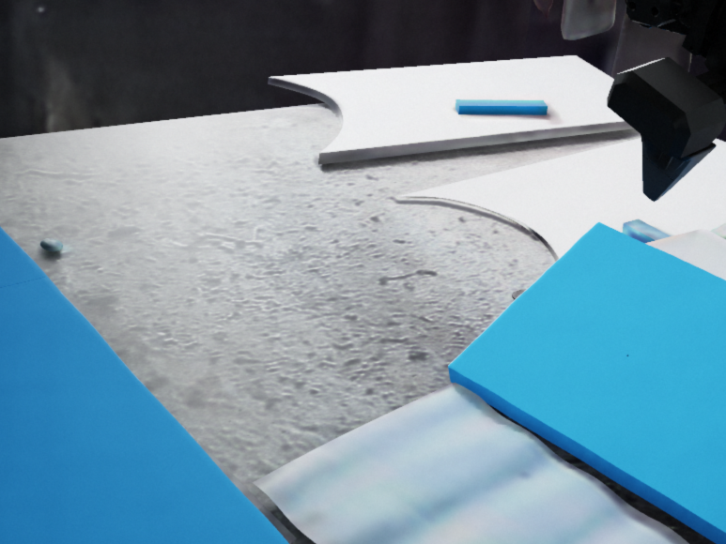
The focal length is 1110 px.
Question: What margin of depth does the white board @ (379, 96) have over the point at (666, 198)?
a: 40 cm b: 8 cm c: 87 cm d: 18 cm
Answer: d

Question: What margin of depth does the point at (508, 218) have over the thick blue foam block @ (701, 423)?
a: 15 cm b: 32 cm
Answer: b

Question: What margin of depth does the point at (669, 200) have over the point at (494, 424)?
a: 32 cm b: 49 cm c: 21 cm
Answer: a

Question: Depth reading at the small blue stick @ (464, 107)?
a: 122 cm b: 266 cm c: 56 cm
Answer: a

Question: Range to the point at (631, 395)?
a: 51 cm b: 74 cm
Answer: b

